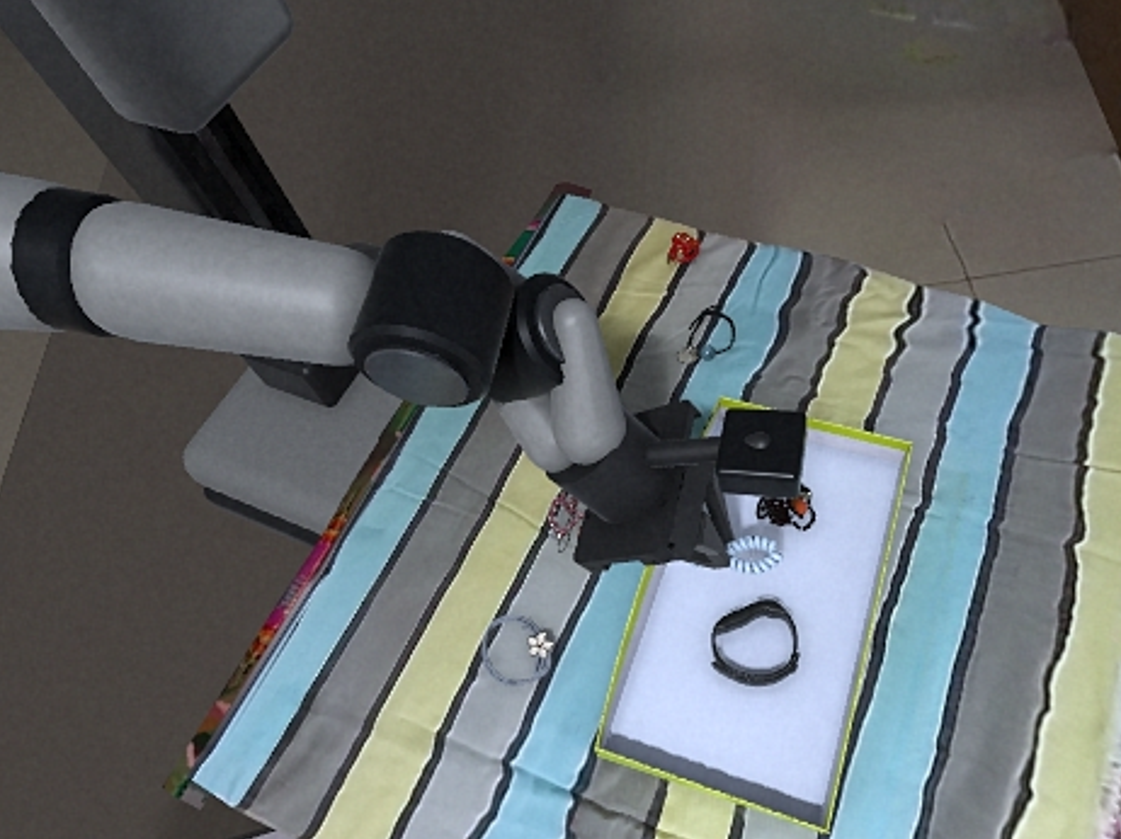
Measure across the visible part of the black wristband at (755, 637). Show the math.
Actual span ≈ 5.8 cm
Edge pixels: (755, 601), (755, 685)
Span in the image = 685 - 601 = 84 px
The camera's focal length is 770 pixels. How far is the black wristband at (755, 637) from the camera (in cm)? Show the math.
Depth = focal length × actual span / span in the image = 770 × 5.8 / 84 = 53.2 cm
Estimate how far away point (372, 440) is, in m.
1.06
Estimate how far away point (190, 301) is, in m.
0.33
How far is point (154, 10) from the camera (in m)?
0.58
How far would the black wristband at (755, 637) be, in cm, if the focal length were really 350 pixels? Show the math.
Depth = focal length × actual span / span in the image = 350 × 5.8 / 84 = 24.2 cm
